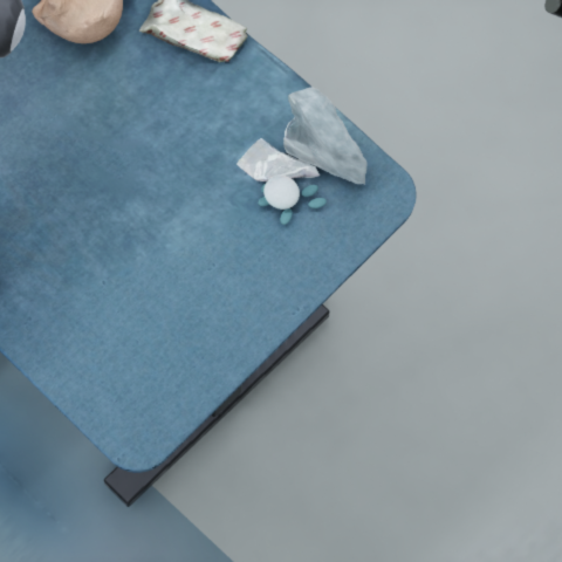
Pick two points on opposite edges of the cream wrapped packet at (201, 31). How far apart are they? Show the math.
Physical span ≈ 17.5 cm
Edges: (149, 9), (239, 47)
Apparent span = √((239 - 149)² + (47 - 9)²) = 98 px
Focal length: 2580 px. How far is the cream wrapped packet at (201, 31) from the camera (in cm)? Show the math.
Depth = focal length × physical span / apparent span = 2580 × 17.5 / 98 = 460.7 cm
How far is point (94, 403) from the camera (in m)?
4.317
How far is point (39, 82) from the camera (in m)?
4.526
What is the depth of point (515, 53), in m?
5.327
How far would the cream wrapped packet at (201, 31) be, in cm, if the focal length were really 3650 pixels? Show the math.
Depth = focal length × physical span / apparent span = 3650 × 17.5 / 98 = 651.8 cm
